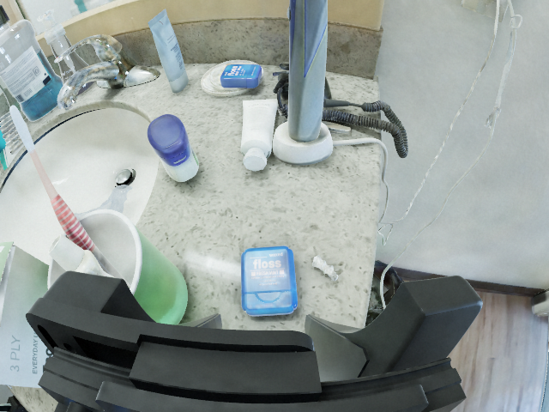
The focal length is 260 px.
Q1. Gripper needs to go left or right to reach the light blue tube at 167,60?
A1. left

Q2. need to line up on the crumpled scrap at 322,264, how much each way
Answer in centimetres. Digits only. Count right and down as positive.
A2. [4.6, -0.3]

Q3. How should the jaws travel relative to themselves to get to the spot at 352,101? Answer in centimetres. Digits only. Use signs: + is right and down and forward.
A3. [11.3, -11.7, 22.8]

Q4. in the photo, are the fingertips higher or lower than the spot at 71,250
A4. lower

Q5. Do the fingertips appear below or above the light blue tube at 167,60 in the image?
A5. below

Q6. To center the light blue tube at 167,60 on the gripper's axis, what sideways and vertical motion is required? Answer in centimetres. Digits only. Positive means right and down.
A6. [-13.0, -17.9]

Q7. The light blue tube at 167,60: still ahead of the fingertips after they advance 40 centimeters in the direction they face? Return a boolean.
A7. false

